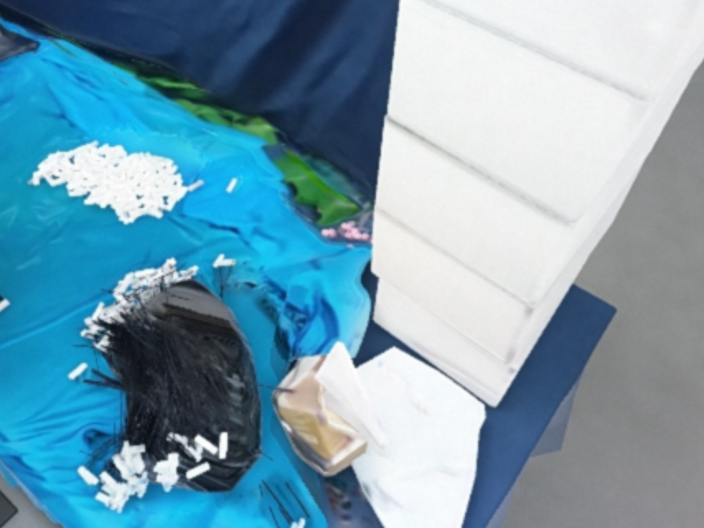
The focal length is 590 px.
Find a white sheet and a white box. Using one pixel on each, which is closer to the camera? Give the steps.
White sheet: at (406, 403), depth ≈ 79.4 cm
White box: at (460, 104), depth ≈ 52.3 cm
Comparison: 52.3 < 79.4
Closer: white box
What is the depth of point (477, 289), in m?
0.669
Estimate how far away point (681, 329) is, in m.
1.770
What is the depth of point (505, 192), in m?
0.546
